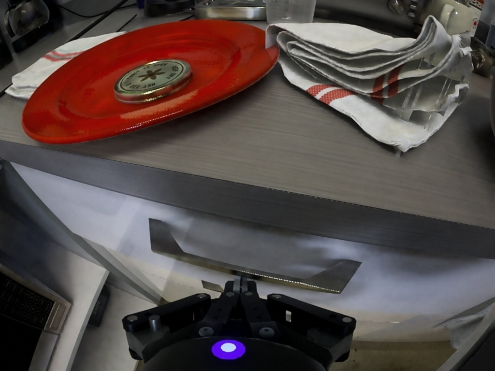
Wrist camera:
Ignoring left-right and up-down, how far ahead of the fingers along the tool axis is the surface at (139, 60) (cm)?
4.7 cm
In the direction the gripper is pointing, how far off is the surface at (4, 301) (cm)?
5.1 cm
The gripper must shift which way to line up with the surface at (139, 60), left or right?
left
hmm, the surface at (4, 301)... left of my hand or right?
left
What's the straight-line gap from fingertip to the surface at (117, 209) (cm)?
13.3 cm
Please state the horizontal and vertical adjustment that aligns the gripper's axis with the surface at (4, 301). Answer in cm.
left: 41.7 cm, down: 11.9 cm
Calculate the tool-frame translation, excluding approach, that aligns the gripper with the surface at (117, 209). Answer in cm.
left: 11.8 cm, up: 5.8 cm
